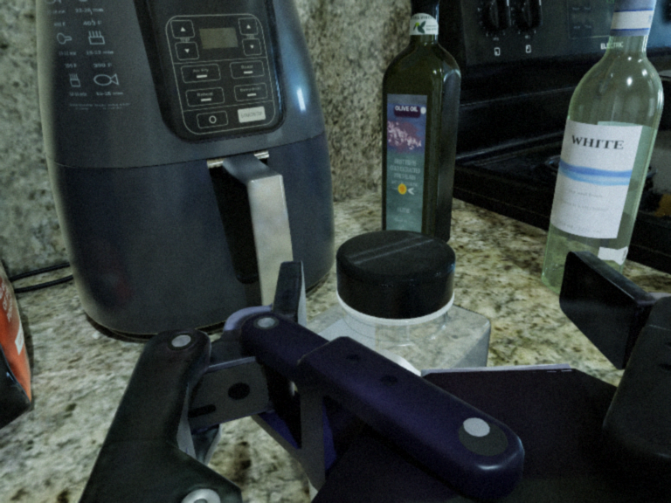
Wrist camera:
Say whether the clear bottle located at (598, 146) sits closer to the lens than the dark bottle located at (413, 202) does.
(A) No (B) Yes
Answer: (B) Yes
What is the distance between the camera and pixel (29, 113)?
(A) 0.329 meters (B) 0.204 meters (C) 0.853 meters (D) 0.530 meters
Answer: (D) 0.530 meters
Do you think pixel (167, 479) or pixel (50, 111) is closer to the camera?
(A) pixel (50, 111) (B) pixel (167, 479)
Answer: (B) pixel (167, 479)
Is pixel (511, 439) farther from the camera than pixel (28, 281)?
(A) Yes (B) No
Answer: (B) No
